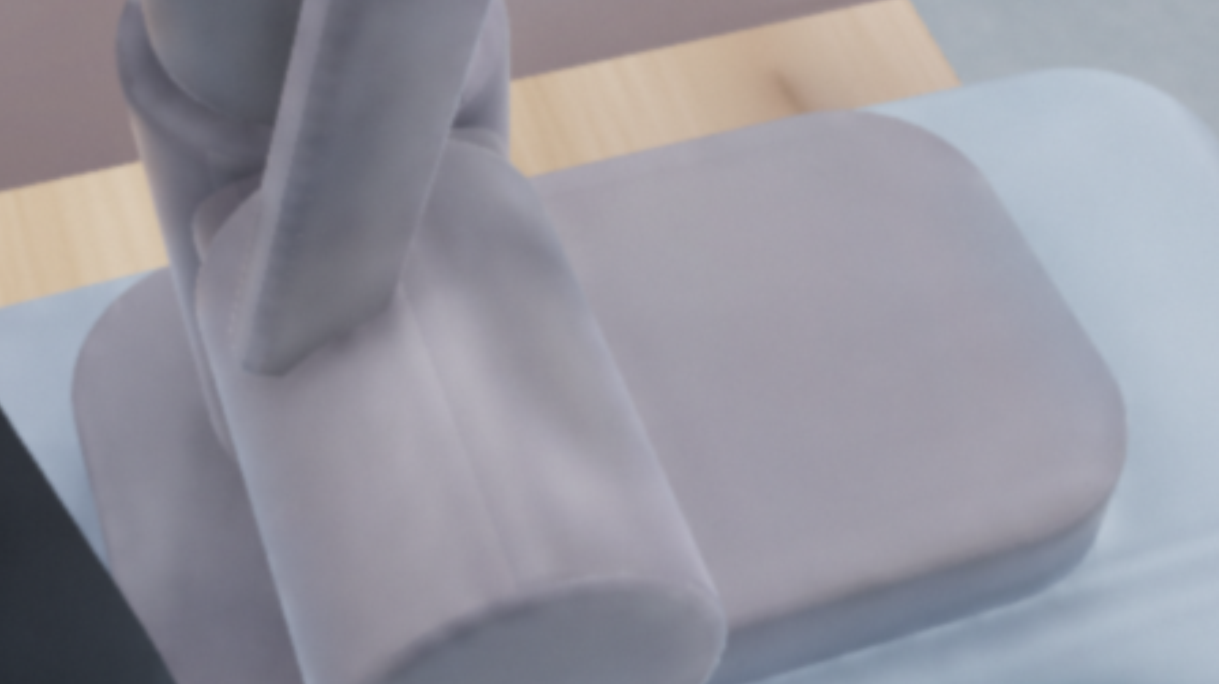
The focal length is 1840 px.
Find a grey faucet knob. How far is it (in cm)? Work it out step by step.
Location: (462, 350)
Edge pixels: (223, 407), (586, 296)
Span in the image = sqrt((586 - 223)^2 + (407 - 296)^2) = 380 px
Physical span: about 2.4 cm
Distance = focal length * physical span / span in the image = 1840 * 2.4 / 380 = 11.6 cm
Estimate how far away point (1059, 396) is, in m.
0.162
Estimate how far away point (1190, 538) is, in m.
0.168
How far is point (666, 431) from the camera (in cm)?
15.9
